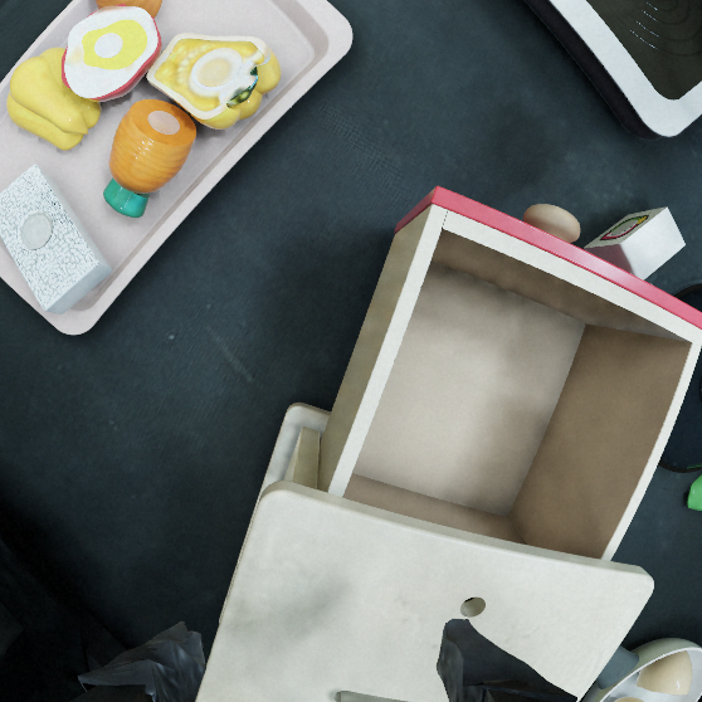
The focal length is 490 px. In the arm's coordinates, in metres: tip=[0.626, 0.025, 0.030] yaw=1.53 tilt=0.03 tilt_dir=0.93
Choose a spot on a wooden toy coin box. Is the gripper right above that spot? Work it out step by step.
Wooden toy coin box: pixel (510, 415)
Where the gripper would land: (324, 561)
Gap right in the picture ≈ 0.089 m
Gap up in the picture ≈ 0.018 m
Picture right, in the arm's axes = (cos(yaw), sin(yaw)) = (cos(1.53), sin(1.53)) = (0.041, 0.999)
Picture up, in the arm's axes = (-sin(yaw), cos(yaw)) = (-0.999, 0.041)
Move = gap right * picture right + gap up * picture up = 0.089 * (0.041, 0.999) + 0.018 * (-0.999, 0.041) = (-0.014, 0.090) m
New position = tip + move = (0.626, 0.025) + (-0.014, 0.090) = (0.612, 0.115) m
Distance to move = sqrt((-0.014)^2 + 0.090^2) = 0.091 m
Lined up (within 0.02 m)? 0.091 >= 0.02, so no
